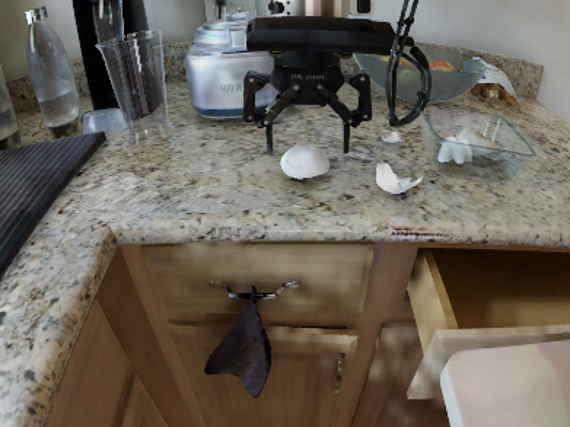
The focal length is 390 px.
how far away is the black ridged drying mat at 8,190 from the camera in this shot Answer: 0.516 m.
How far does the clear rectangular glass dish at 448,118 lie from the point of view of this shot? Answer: 0.599 m.
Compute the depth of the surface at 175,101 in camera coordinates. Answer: 0.820 m.
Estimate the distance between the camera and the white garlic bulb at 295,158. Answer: 0.489 m.
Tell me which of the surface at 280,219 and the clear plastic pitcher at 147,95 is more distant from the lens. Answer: The clear plastic pitcher at 147,95.
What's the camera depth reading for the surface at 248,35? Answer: 0.325 m.
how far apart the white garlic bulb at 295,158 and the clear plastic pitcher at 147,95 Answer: 0.281 m.
